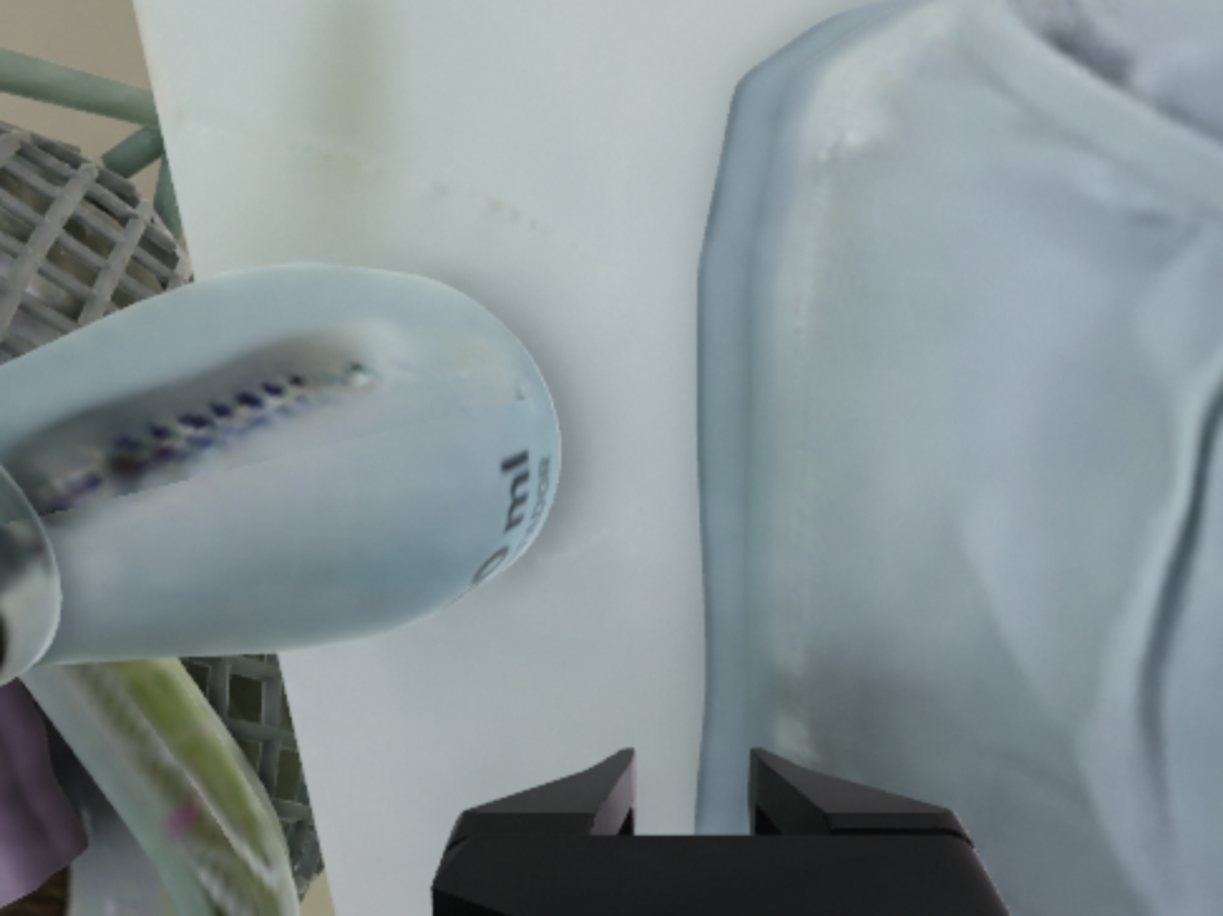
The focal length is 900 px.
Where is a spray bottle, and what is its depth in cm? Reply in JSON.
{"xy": [164, 411], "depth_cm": 12.6}
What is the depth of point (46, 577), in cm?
10.8
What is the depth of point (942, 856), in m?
0.113
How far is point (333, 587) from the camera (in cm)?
15.5
